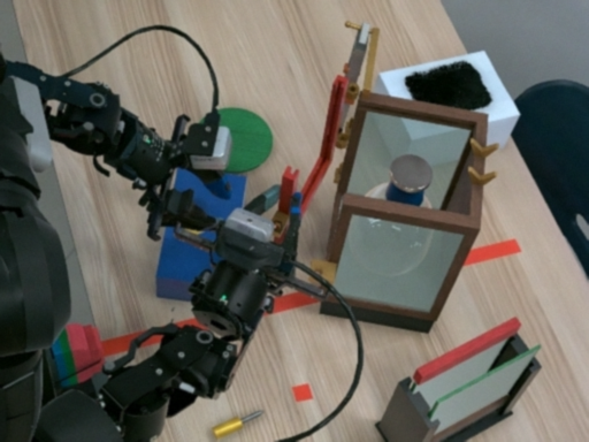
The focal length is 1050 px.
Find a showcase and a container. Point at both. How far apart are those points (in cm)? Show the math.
Showcase: at (418, 259), depth ≈ 112.0 cm
Container: at (408, 185), depth ≈ 111.5 cm
Offset across the image ≈ 7.9 cm
Depth offset = 112.0 − 111.5 = 0.5 cm
Straight-line distance = √(offset across the image² + depth offset²) = √(7.9² + 0.5²) = 7.9 cm
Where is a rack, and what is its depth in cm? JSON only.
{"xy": [412, 423], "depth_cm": 109.4}
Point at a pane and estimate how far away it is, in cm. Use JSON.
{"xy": [495, 391], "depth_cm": 113.8}
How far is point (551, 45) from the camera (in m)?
2.022
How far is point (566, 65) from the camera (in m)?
2.038
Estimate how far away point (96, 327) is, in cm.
118.8
